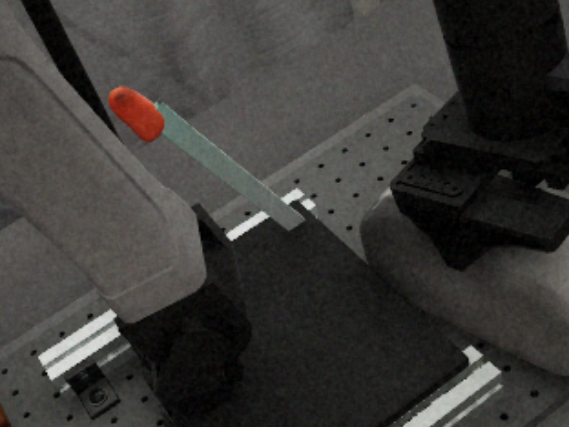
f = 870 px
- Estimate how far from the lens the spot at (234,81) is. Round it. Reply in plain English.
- The spot at (234,81) sits 233 cm from the camera.
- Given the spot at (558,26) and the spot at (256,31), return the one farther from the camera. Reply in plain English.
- Between the spot at (558,26) and the spot at (256,31), the more distant from the lens is the spot at (256,31).
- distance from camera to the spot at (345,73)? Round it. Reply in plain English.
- The image puts the spot at (345,73) at a depth of 85 cm.
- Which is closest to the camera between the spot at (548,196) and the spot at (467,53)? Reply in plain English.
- When the spot at (548,196) and the spot at (467,53) are compared by distance to the camera, the closer is the spot at (467,53).
